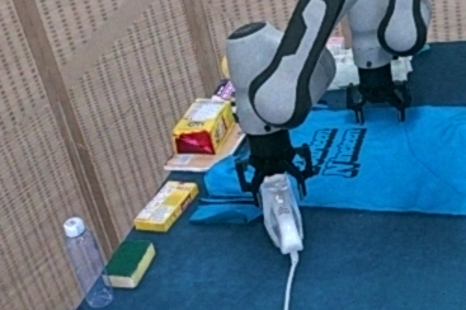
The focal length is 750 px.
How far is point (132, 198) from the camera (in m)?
2.552
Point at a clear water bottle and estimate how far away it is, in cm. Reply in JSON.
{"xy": [78, 250], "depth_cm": 129.6}
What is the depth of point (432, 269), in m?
1.284
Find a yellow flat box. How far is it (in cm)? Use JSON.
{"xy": [166, 203], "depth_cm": 159.3}
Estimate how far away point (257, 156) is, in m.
1.328
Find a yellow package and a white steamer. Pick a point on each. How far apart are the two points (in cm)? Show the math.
Yellow package: pixel (212, 126), depth: about 175.5 cm
White steamer: pixel (274, 208), depth: about 138.5 cm
Difference in the image plane: about 21.7 cm
Depth difference = 175.5 - 138.5 = 37.0 cm
Straight-line distance = sqrt(difference in the image plane^2 + depth difference^2) = sqrt(21.7^2 + 37.0^2) = 42.9 cm
